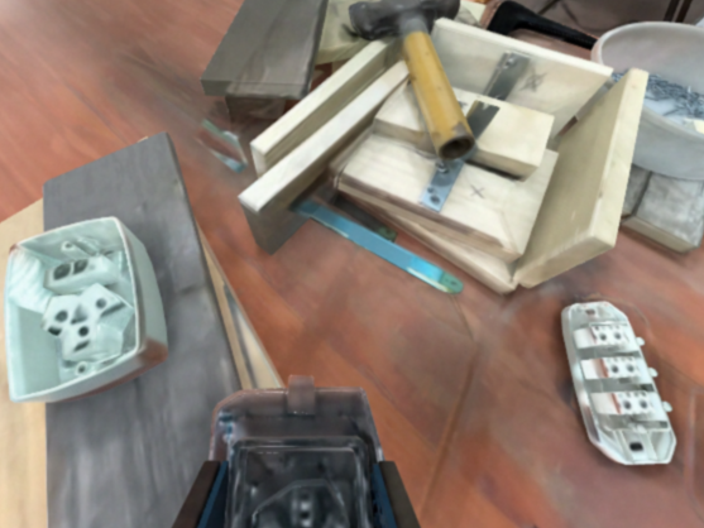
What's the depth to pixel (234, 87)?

239 millimeters

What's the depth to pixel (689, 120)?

357 millimeters

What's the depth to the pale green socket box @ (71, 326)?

128 millimeters

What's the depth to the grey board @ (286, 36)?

266 millimeters

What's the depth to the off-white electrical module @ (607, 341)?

233 millimeters

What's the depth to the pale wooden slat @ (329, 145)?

224 millimeters

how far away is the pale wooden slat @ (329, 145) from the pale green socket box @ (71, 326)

193 millimeters

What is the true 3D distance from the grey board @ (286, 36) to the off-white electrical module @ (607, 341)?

359 millimeters

